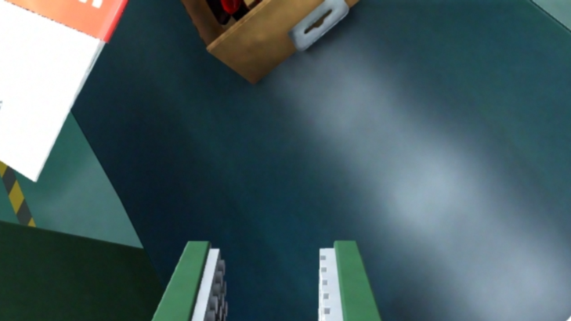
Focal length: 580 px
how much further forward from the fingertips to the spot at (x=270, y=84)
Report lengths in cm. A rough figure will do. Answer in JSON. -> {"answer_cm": 37}
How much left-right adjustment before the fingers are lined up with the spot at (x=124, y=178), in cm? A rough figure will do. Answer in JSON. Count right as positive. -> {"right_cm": -15}
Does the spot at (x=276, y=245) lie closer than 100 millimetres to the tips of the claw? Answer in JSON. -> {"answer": false}
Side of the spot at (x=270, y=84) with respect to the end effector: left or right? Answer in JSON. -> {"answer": "left"}
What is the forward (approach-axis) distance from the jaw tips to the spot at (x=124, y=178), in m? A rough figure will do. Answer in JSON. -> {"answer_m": 0.39}
